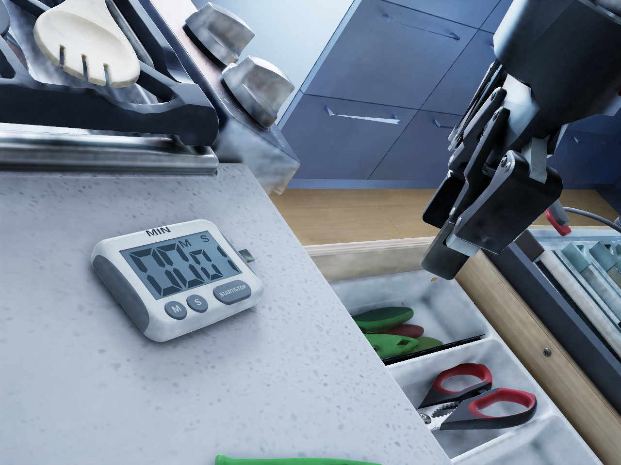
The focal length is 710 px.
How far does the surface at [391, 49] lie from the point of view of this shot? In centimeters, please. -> The z-distance from the camera to the surface at [391, 49] is 192.1 centimetres.
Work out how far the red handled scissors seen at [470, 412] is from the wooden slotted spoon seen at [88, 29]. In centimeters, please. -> Going straight from the red handled scissors seen at [470, 412] to the wooden slotted spoon seen at [88, 29] covers 44.4 centimetres.
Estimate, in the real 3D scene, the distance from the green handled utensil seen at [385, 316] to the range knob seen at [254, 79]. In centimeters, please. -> The straight-line distance between the green handled utensil seen at [385, 316] and the range knob seen at [254, 79] is 29.4 centimetres.
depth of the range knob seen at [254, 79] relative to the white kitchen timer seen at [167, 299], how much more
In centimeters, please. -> The camera's distance to the range knob seen at [254, 79] is greater than its distance to the white kitchen timer seen at [167, 299] by 16.5 centimetres.
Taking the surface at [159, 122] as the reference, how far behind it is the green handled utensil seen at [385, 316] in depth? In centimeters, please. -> The depth of the green handled utensil seen at [385, 316] exceeds that of the surface at [159, 122] by 27.9 centimetres.
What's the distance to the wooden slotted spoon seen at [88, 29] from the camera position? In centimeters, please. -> The depth of the wooden slotted spoon seen at [88, 29] is 43.3 centimetres.
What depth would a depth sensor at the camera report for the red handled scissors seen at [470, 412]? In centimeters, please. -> The red handled scissors seen at [470, 412] is at a depth of 63.4 centimetres.
